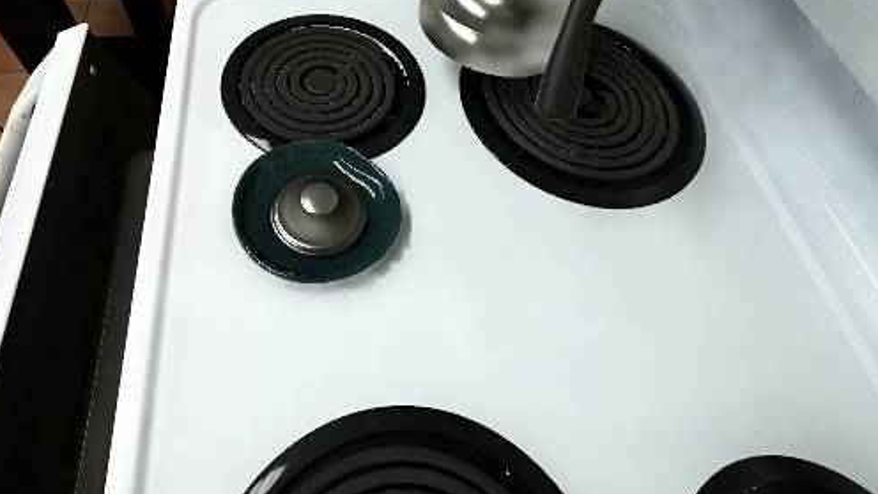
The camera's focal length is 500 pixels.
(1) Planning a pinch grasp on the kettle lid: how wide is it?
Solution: 7.4 cm.
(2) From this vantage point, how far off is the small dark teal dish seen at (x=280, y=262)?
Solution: 37.2 cm.
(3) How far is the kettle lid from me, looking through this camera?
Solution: 38.8 cm.
